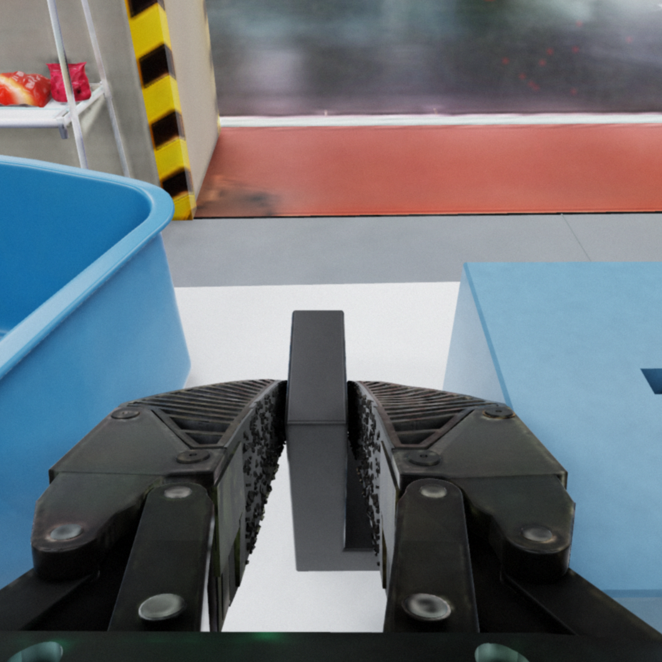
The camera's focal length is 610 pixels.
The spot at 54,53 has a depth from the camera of 66 in.
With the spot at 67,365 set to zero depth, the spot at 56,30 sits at 44 in.
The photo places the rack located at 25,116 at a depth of 59 in.
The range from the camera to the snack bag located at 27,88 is 60 in.
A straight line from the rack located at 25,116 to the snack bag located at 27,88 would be 4 in long.
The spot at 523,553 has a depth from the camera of 3 in.
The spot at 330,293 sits 14 in from the camera.
